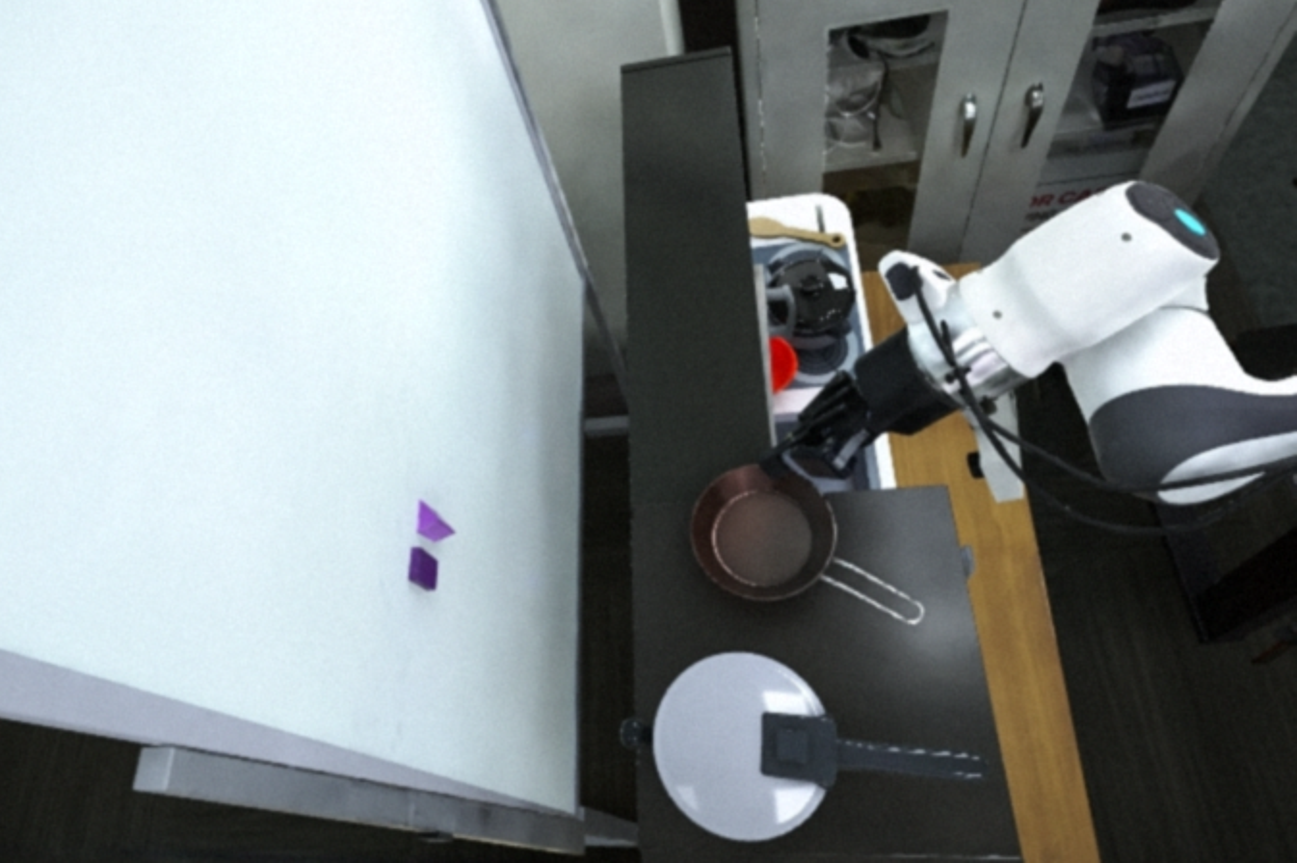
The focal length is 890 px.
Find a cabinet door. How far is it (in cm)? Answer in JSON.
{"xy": [900, 170], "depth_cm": 182.1}
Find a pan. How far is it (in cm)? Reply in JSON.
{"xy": [767, 544], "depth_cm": 78.2}
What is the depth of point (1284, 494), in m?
1.86
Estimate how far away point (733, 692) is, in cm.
65.9
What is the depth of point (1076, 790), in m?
1.42
